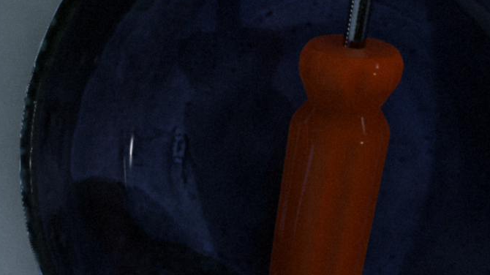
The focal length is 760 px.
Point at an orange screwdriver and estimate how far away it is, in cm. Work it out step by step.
Location: (314, 230)
Opposite edges: (289, 127), (387, 147)
Size in the image = √((387 − 289)² + (147 − 127)²) = 100 px
Physical size ≈ 3.0 cm
Depth = focal length × physical size / size in the image = 760 × 3.0 / 100 = 22.8 cm
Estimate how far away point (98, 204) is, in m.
0.25
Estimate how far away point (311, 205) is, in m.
0.23
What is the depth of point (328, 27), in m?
0.26
